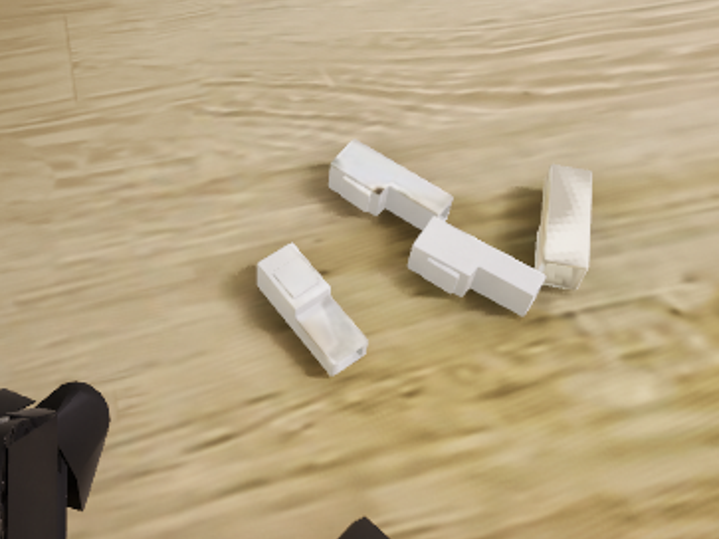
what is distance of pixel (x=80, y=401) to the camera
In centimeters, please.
13.3cm
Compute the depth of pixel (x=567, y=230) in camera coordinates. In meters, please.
0.201m
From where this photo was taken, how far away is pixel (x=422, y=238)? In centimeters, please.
19.7cm
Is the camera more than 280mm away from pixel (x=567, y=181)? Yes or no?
No
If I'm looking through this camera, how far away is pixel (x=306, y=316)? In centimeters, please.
18.9cm
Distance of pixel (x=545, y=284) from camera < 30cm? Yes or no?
Yes
